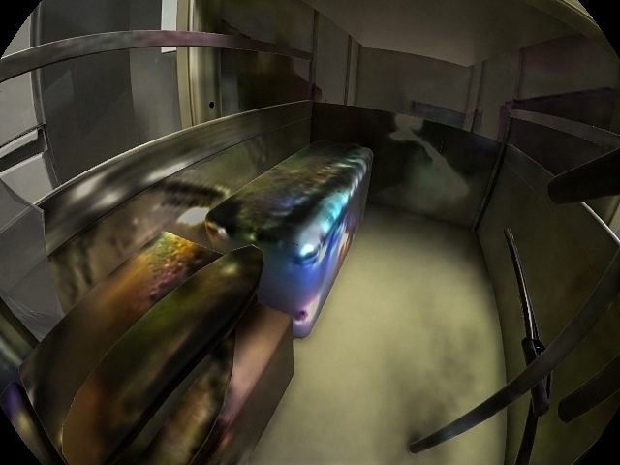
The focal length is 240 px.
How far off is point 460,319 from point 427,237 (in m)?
0.144

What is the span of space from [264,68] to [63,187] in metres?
0.271

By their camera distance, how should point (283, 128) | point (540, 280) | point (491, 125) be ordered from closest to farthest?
1. point (540, 280)
2. point (283, 128)
3. point (491, 125)

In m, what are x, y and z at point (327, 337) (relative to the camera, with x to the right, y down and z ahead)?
(0.016, 0.092, 0.201)

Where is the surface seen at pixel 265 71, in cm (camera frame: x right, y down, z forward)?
(-5.7, -20.9, 26.6)

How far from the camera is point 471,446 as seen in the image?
0.350ft

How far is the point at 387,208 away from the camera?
392 mm

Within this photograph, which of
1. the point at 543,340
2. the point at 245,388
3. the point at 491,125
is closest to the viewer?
the point at 245,388

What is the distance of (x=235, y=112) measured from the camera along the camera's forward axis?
0.245 meters

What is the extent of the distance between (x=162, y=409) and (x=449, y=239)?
0.379 metres

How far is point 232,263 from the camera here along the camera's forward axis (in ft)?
0.319

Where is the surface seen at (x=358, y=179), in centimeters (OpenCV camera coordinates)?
(4.7, -5.0, 22.7)

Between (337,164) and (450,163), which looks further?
(450,163)

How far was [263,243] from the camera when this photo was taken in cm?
14.3

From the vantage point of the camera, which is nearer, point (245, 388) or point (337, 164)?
point (245, 388)

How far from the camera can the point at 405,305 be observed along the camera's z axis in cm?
23.0

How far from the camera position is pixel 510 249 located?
0.123 meters

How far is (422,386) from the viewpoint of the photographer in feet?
0.520

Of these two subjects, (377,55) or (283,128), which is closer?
(283,128)

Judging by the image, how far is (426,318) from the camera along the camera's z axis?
216 millimetres

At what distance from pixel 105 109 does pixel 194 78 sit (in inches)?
15.92

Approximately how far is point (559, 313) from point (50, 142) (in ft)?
1.904

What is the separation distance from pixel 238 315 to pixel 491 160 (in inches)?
15.18
